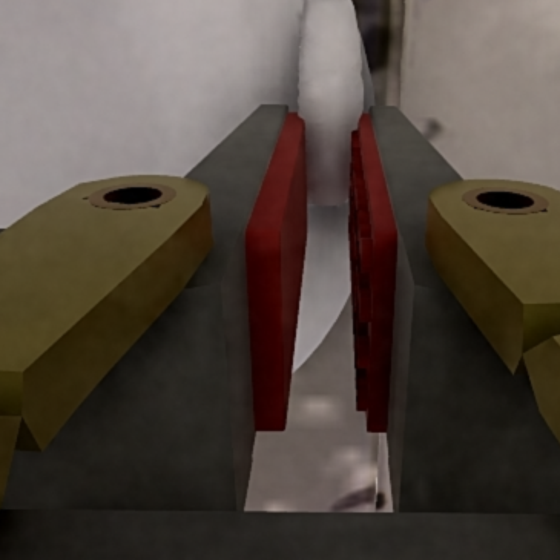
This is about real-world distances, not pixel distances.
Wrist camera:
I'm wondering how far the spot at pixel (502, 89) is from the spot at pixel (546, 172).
Approx. 2.4 cm.

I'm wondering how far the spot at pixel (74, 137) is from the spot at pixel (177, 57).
Approx. 2.6 cm.

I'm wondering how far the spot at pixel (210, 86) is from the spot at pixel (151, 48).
Approx. 1.2 cm.

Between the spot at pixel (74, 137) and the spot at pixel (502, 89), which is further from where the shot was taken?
The spot at pixel (502, 89).

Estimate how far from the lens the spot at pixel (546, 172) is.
Approx. 15.7 cm.

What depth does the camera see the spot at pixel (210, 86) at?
Approx. 11.5 cm.

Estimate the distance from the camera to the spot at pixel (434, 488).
Approx. 4.9 cm.

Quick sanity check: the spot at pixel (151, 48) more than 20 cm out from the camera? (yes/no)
No.

